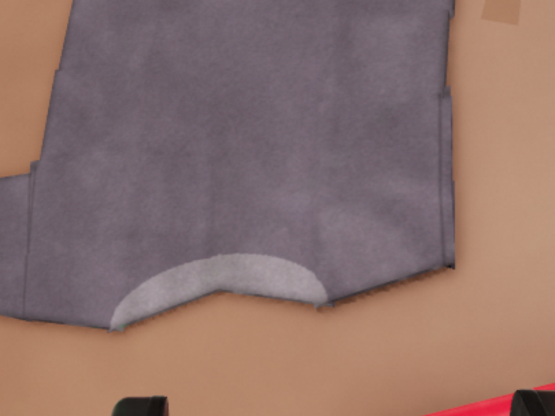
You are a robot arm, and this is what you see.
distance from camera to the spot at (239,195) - 24.7 inches.
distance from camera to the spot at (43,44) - 29.6 inches.
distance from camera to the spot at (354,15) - 25.4 inches.
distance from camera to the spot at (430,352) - 21.5 inches.
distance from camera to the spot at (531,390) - 4.3 inches.
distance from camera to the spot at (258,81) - 25.8 inches.
